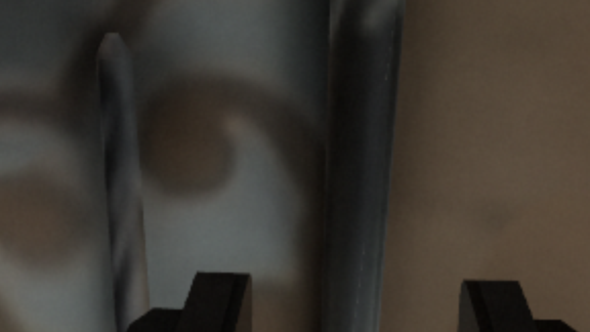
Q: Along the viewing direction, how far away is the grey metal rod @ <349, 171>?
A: It's 0.177 meters away.
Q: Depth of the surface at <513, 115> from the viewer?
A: Its depth is about 0.184 meters.
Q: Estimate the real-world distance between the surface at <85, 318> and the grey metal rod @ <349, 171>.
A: I'd say 0.050 meters.
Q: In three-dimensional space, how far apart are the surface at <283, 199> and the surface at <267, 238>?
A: Approximately 0.007 meters.
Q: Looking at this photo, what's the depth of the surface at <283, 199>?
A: Close to 0.189 meters.
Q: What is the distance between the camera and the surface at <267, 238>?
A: The depth is 0.191 meters.
